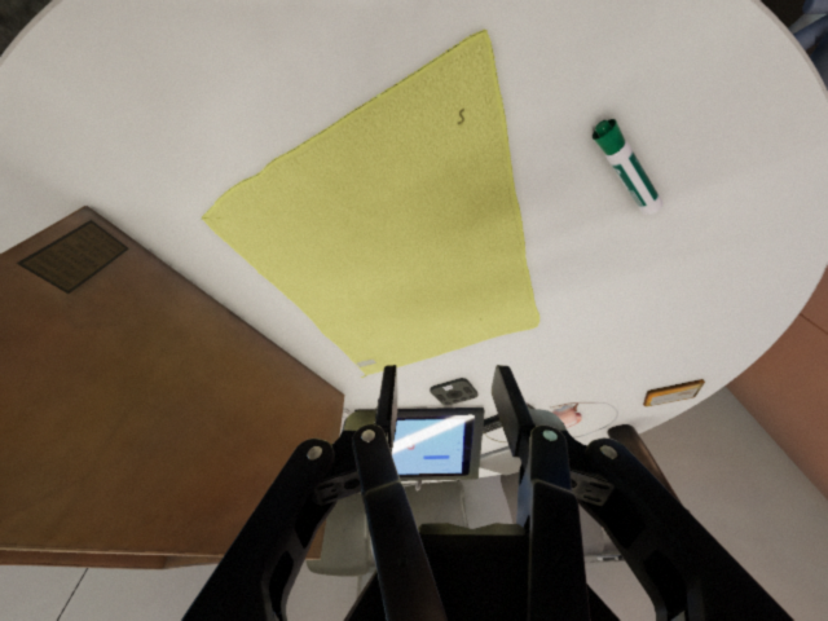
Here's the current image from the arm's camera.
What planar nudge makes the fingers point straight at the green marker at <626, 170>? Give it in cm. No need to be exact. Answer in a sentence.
Shift it 18 centimetres right and 9 centimetres up.
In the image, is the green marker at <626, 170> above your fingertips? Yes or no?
Yes.
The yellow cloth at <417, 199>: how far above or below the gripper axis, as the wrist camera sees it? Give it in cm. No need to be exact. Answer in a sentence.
Moving 6 centimetres up aligns it.
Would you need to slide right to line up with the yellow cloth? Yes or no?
No.
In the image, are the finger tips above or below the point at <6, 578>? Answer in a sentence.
The finger tips appear above the point at <6, 578> in the image.
